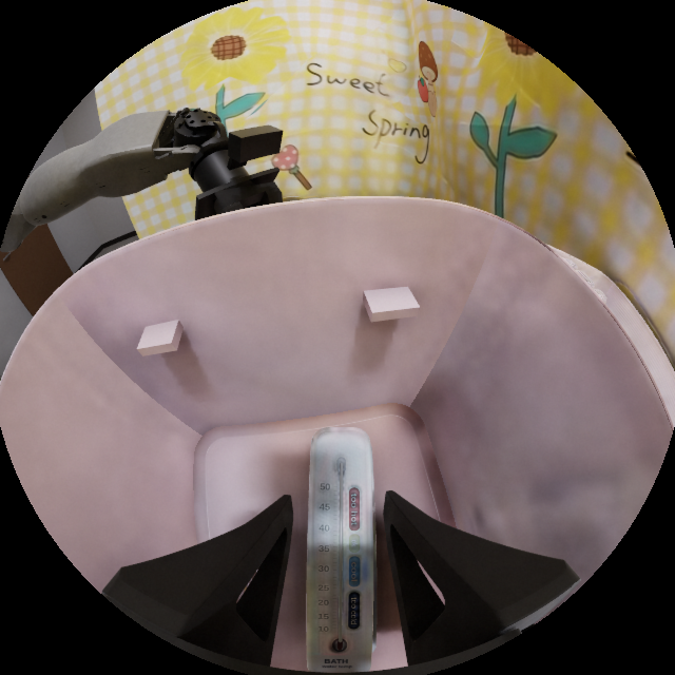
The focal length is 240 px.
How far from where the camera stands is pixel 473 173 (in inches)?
9.09

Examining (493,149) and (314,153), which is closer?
(493,149)

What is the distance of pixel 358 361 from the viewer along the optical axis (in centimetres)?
10.7

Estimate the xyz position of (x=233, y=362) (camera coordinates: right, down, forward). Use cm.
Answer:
(-4.3, 1.0, 9.2)

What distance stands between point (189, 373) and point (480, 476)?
138 mm

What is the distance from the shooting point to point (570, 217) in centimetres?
11.8

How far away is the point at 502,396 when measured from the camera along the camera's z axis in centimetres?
7.2

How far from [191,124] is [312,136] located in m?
0.229

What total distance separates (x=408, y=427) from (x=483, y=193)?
29.5cm

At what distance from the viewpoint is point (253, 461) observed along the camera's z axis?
0.129m

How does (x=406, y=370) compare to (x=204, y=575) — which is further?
(x=406, y=370)

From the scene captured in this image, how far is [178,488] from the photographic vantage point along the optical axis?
9.4 centimetres

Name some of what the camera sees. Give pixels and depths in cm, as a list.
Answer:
- white thermometer (343,600): 5.9 cm

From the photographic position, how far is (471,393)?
0.297 ft

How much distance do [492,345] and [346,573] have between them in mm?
113

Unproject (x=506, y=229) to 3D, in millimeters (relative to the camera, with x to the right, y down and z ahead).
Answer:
(50, -32, 54)

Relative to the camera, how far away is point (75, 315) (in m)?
0.047

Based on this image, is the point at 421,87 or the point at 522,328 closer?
the point at 522,328
